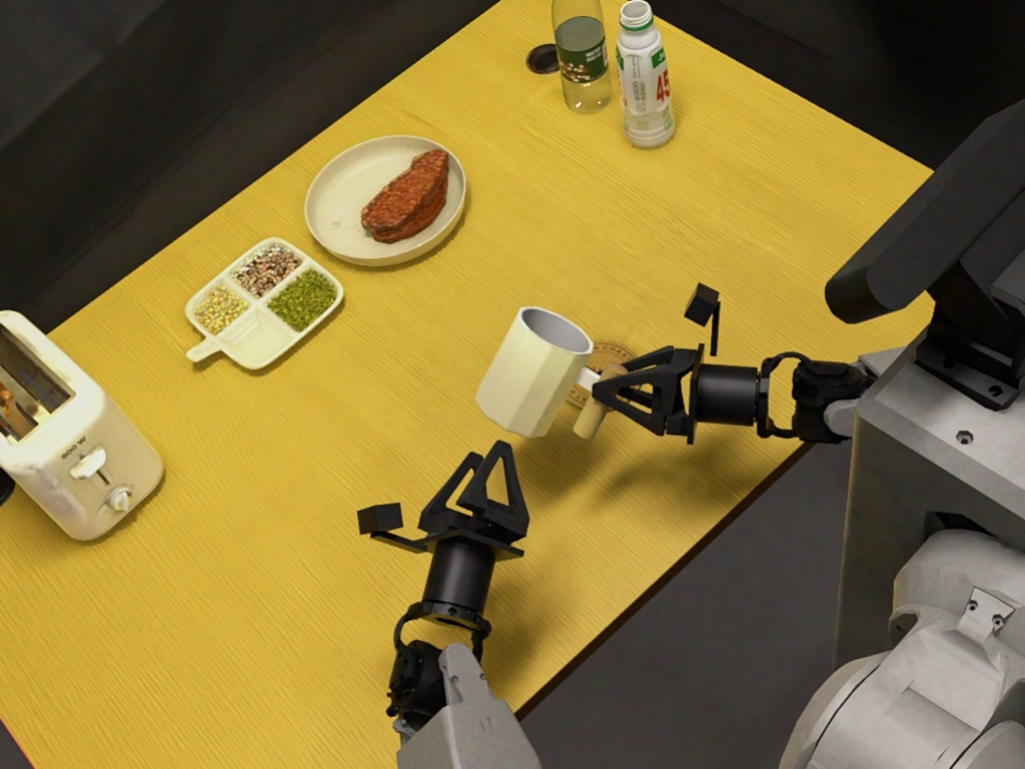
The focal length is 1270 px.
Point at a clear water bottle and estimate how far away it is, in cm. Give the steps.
Position in the image: (578, 83)
Endpoints: (558, 59), (607, 52)
Span in pixels = sqrt((607 - 558)^2 + (59 - 52)^2) = 49 px
Actual span: about 6.2 cm
Distance = focal length * actual span / span in pixels = 1270 * 6.2 / 49 = 160.7 cm
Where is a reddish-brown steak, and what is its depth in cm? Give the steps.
Position in the image: (382, 212)
Endpoints: (370, 231), (447, 154)
Span in pixels = sqrt((447 - 370)^2 + (231 - 154)^2) = 109 px
Actual span: about 14.4 cm
Distance = focal length * actual span / span in pixels = 1270 * 14.4 / 109 = 167.8 cm
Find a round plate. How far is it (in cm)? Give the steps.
Position in the image: (383, 162)
Endpoints: (308, 226), (464, 174)
Span in pixels = sqrt((464 - 308)^2 + (226 - 174)^2) = 164 px
Actual span: about 21.1 cm
Distance = focal length * actual span / span in pixels = 1270 * 21.1 / 164 = 163.4 cm
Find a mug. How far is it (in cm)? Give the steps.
Position in the image: (521, 377)
Endpoints: (508, 431), (581, 329)
Span in pixels = sqrt((581 - 508)^2 + (431 - 329)^2) = 125 px
Actual span: about 12.7 cm
Distance = focal length * actual span / span in pixels = 1270 * 12.7 / 125 = 129.0 cm
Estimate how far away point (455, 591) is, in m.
1.114
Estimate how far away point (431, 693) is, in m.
1.083
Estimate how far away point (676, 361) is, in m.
1.208
